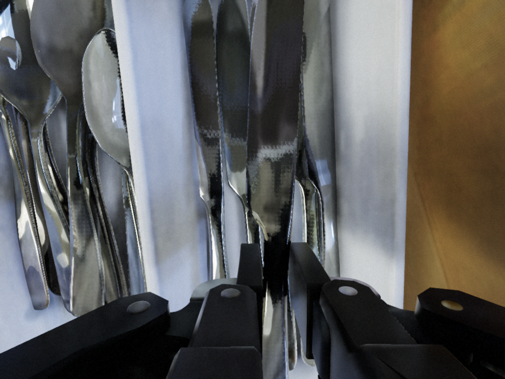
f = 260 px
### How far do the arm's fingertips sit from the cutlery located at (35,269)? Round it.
approx 13 cm

